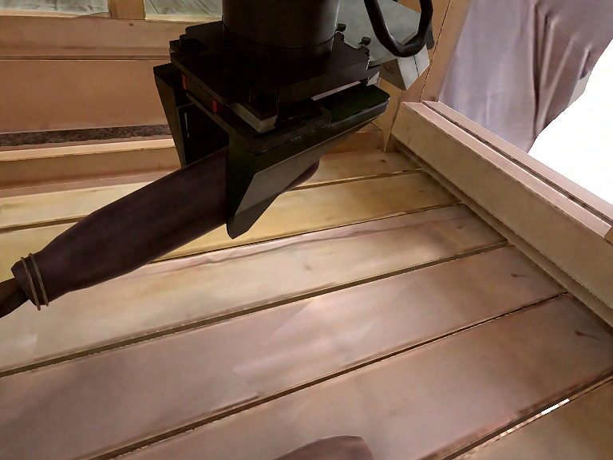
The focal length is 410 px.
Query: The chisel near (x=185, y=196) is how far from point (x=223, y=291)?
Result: Straight line: 14.6 cm.
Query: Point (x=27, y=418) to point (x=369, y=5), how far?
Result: Straight line: 30.4 cm.
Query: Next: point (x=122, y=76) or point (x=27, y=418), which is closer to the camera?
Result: Point (x=27, y=418), I think.
